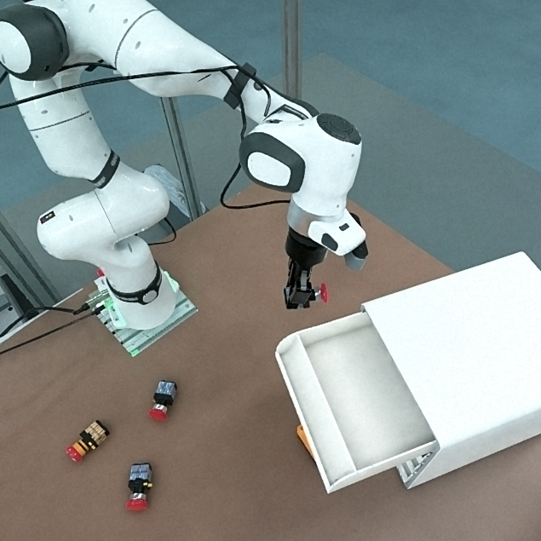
Which is further into the scene, pixel x=268, y=307 or the white storage container at pixel x=486, y=368?

Between pixel x=268, y=307 and the white storage container at pixel x=486, y=368, the greater distance from the camera belongs to pixel x=268, y=307.

Q: distance between pixel x=460, y=456 and the white storage container at pixel x=486, y=368, in centimetres? A rough figure will do.

distance from pixel x=460, y=456 to the white storage container at pixel x=486, y=368 is roughly 18cm

Could you estimate how far pixel x=58, y=331 is from the camera, in centimetres? A rough figure will do.

The distance from the camera to pixel x=58, y=331 is 121cm.

Tell me if pixel x=354, y=264 is nearer to the camera than 140cm.

Yes.

Looking at this photo, would you say pixel x=336, y=222 is nearer to the camera than pixel x=460, y=456?

Yes.

what depth is pixel x=133, y=24 at
Use centimetres. A rough figure will do.

The z-distance from the camera to pixel x=133, y=24 is 66cm.

